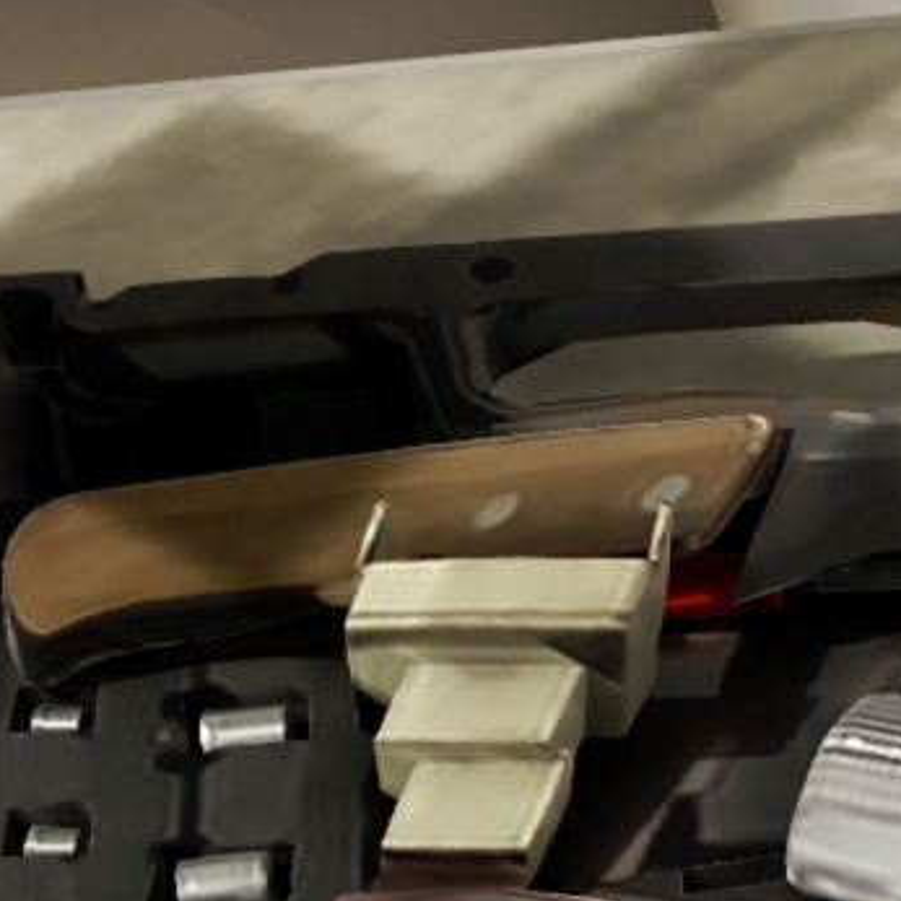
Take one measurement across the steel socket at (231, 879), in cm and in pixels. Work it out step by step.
True size ~ 1.6 cm
Edges: (176, 887), (274, 874)
Size in pixels = sqrt((274 - 176)**2 + (887 - 874)**2) = 99 px
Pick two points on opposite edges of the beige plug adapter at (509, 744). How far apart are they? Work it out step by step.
True size ~ 5.3 cm
Edges: (508, 558), (511, 887)
Size in pixels = sqrt((511 - 508)**2 + (887 - 558)**2) = 329 px
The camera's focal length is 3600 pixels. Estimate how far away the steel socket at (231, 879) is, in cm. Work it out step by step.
Depth = focal length * true size / size in pixels = 3600 * 1.6 / 99 = 58.2 cm
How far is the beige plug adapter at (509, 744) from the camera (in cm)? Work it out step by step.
Depth = focal length * true size / size in pixels = 3600 * 5.3 / 329 = 58.0 cm
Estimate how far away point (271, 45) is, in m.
2.325
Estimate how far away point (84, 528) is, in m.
0.633
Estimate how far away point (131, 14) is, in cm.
236.7
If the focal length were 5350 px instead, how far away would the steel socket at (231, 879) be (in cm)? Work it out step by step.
Depth = focal length * true size / size in pixels = 5350 * 1.6 / 99 = 86.5 cm
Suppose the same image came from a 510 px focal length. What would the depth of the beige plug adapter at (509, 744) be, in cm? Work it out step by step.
Depth = focal length * true size / size in pixels = 510 * 5.3 / 329 = 8.2 cm
